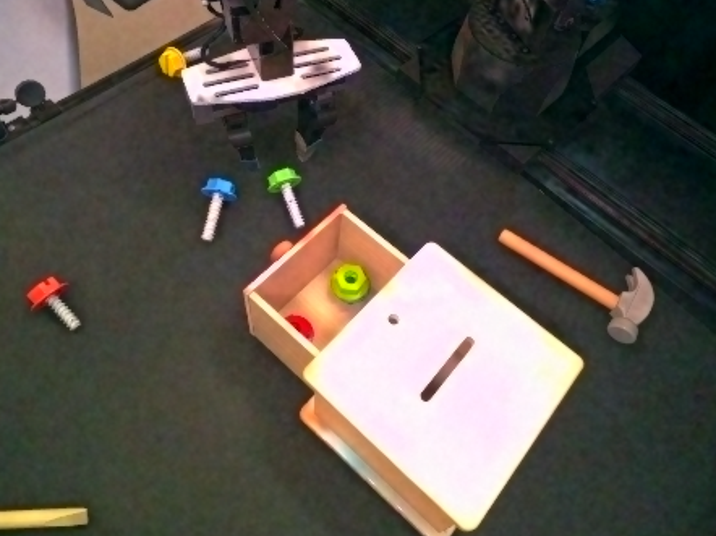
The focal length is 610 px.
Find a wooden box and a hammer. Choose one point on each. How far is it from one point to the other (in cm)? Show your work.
Wooden box: pixel (483, 370), depth ≈ 43.8 cm
Hammer: pixel (629, 316), depth ≈ 57.0 cm
Difference in the image plane ≈ 16.0 cm
Depth difference = 57.0 − 43.8 = 13.2 cm
Straight-line distance = √(difference in the image plane² + depth difference²) = √(16.0² + 13.2²) = 20.7 cm
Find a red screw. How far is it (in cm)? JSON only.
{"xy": [39, 298], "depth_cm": 51.6}
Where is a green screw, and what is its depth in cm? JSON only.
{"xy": [285, 182], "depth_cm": 61.1}
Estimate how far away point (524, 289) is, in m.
0.601
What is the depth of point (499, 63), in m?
0.628
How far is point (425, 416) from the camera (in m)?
0.415
